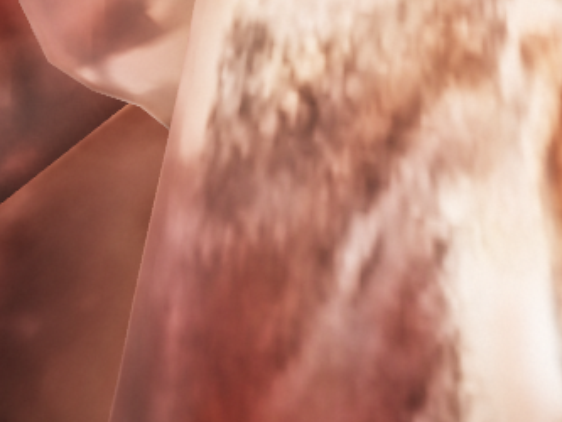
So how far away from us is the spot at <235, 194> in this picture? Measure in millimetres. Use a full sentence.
The z-distance from the camera to the spot at <235, 194> is 117 millimetres.

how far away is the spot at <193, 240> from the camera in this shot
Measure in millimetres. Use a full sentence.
The z-distance from the camera to the spot at <193, 240> is 120 millimetres.

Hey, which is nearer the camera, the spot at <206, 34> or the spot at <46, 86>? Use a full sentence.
Of the spot at <46, 86> and the spot at <206, 34>, the one nearer the lens is the spot at <206, 34>.

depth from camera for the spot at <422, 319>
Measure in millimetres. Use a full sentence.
In camera coordinates, the spot at <422, 319> has a depth of 111 millimetres.

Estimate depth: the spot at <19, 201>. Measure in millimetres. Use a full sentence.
From the lens, the spot at <19, 201> is about 223 millimetres away.

